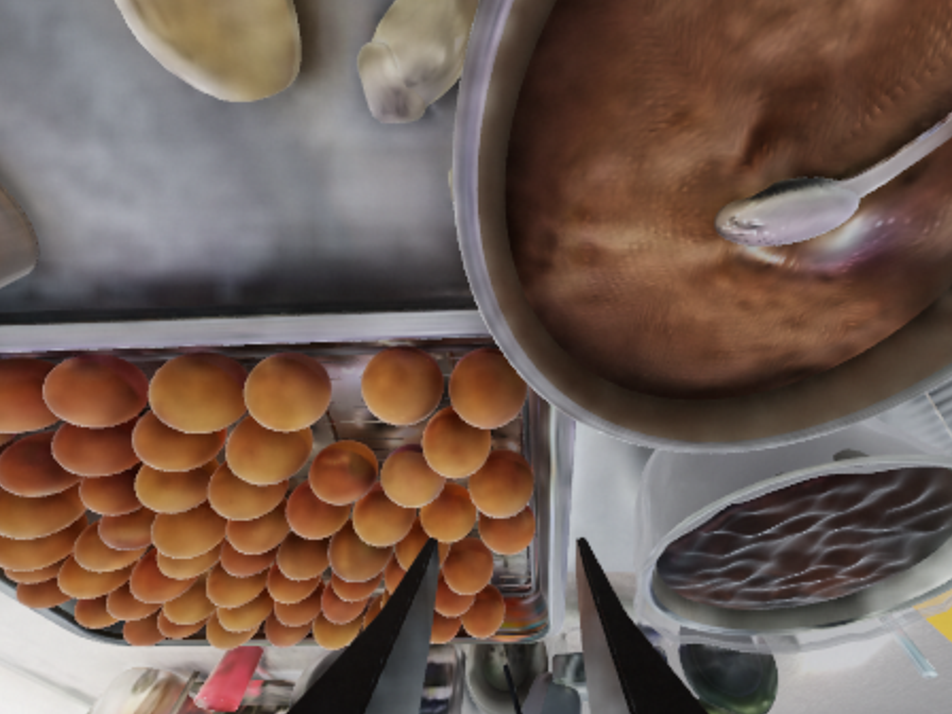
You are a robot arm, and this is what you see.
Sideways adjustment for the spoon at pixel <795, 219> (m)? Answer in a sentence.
Relative to the jaws, the side-to-side position of the spoon at pixel <795, 219> is 0.086 m to the right.
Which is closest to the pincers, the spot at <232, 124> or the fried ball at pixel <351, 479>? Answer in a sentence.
Checking the spot at <232, 124> against the fried ball at pixel <351, 479>, the one nearer my gripper is the fried ball at pixel <351, 479>.
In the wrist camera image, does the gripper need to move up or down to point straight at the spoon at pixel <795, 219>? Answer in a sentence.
For pointing at the spoon at pixel <795, 219>, the required shift in the wrist image is up.
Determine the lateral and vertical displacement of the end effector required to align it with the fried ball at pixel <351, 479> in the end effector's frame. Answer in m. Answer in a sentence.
The in-plane displacement from the gripper axis to the fried ball at pixel <351, 479> amounts to 0.088 m to the left and 0.016 m down.
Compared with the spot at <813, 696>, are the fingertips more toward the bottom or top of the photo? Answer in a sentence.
The fingertips are nearer the top of the photo than the spot at <813, 696>.
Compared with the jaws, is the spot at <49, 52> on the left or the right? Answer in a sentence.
Compared with the jaws, the spot at <49, 52> is off to the left.
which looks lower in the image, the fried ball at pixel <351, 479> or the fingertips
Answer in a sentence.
In the image, the fingertips appear lower than the fried ball at pixel <351, 479>.
